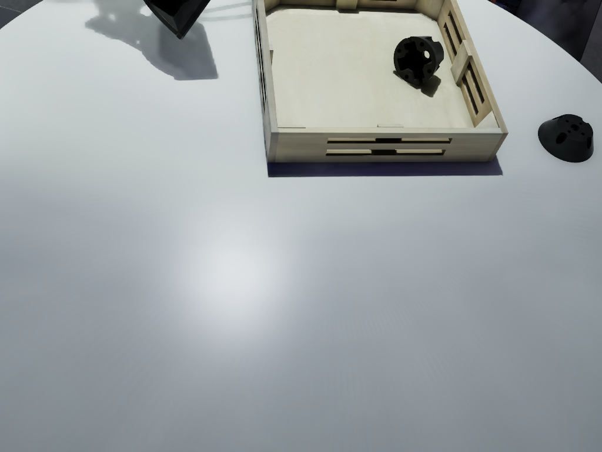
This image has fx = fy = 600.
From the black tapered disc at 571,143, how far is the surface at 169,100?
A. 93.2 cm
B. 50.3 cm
B
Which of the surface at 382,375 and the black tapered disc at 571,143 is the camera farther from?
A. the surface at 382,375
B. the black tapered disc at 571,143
B
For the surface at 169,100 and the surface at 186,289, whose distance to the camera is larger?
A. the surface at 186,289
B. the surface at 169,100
B
